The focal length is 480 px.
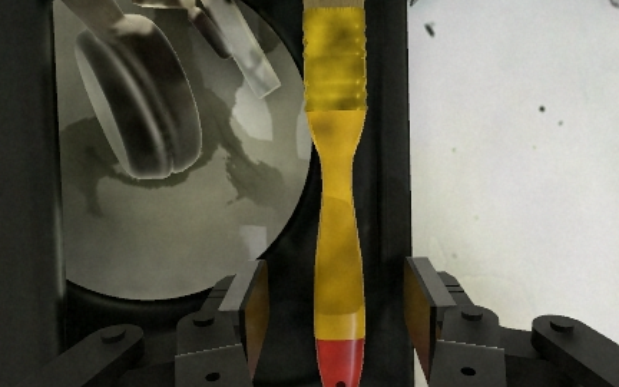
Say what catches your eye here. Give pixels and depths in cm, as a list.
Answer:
- small metal bracket [252,65]: 21.0 cm

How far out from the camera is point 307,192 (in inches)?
6.49

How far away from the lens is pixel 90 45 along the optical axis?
15.6 centimetres

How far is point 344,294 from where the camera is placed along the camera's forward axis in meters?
0.155

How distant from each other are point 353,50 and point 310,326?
9.2 cm

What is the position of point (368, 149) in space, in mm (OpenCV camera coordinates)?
(21, -16, 167)

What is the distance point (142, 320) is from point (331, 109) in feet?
0.311

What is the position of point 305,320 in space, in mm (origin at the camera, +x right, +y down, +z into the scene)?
(-1, 42, 162)

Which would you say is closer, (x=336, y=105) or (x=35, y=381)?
(x=35, y=381)

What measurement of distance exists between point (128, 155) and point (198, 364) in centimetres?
9.9

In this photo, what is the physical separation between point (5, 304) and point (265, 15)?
12.9cm

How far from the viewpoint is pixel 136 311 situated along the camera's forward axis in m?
0.167

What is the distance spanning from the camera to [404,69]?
17.2cm

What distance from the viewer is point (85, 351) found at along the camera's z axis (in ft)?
0.332

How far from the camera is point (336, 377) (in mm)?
156

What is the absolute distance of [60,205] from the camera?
162 millimetres

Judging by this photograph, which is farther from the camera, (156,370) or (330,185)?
(330,185)
